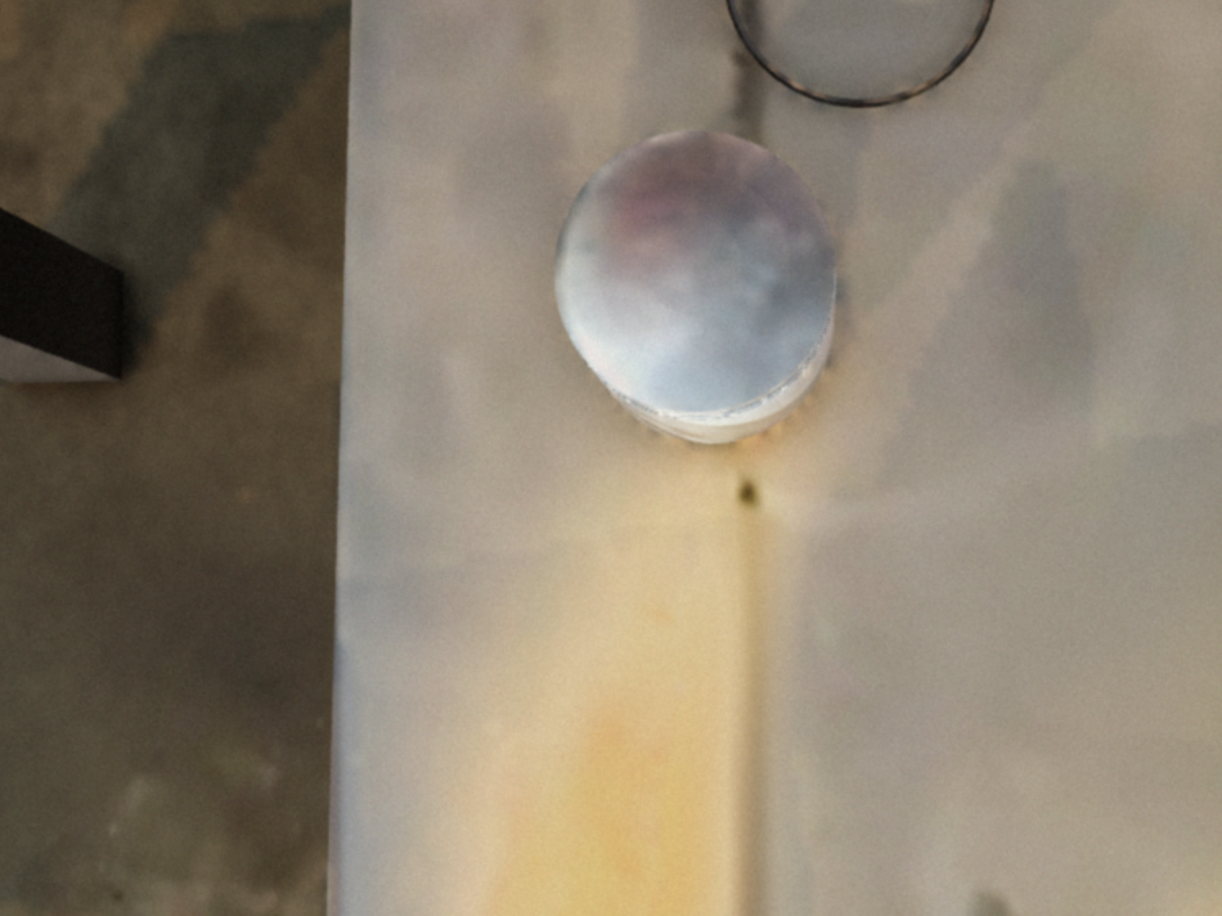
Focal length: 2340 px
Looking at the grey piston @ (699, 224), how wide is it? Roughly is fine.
Approximately 2 inches
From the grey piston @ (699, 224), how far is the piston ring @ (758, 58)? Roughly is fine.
Approximately 3 inches
